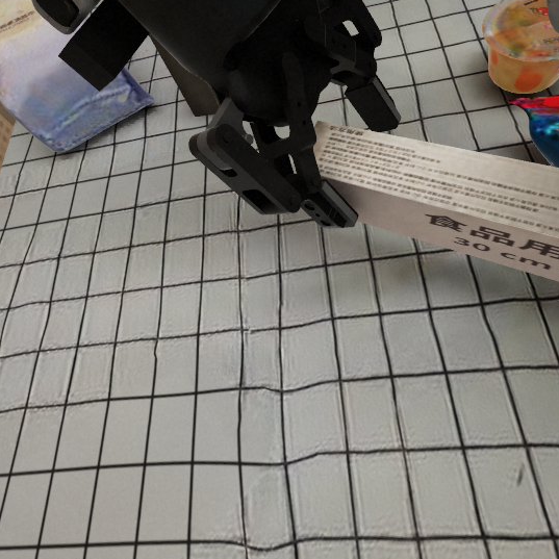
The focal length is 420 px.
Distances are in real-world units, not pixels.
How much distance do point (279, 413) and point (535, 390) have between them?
0.176m

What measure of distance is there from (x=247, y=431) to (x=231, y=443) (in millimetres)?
14

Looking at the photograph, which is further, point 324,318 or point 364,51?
point 324,318

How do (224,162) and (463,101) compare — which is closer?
(224,162)

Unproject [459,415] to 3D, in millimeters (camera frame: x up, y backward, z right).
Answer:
(-92, -287, 122)

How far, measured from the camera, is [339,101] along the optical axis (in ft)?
1.398

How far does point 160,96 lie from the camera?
490 mm

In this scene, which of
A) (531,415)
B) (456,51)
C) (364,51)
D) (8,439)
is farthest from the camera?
(456,51)

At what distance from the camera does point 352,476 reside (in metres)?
0.286

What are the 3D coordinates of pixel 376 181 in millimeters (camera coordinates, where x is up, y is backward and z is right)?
(56, -236, 55)

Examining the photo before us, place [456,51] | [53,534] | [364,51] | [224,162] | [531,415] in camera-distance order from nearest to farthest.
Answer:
1. [224,162]
2. [364,51]
3. [531,415]
4. [53,534]
5. [456,51]

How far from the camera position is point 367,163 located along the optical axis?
0.242 meters

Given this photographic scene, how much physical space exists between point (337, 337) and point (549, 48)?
29.3 cm

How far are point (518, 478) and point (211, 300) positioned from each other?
253 mm

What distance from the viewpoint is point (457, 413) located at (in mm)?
287

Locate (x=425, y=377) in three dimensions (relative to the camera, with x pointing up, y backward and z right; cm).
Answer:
(-6.9, -30.1, 10.4)

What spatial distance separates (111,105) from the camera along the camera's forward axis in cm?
45.1

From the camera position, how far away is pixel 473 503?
266mm

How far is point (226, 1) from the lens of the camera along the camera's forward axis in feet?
0.529

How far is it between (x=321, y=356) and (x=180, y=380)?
114 mm

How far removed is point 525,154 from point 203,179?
0.298 meters

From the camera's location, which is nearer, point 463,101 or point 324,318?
point 324,318

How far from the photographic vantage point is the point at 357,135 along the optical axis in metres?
0.253
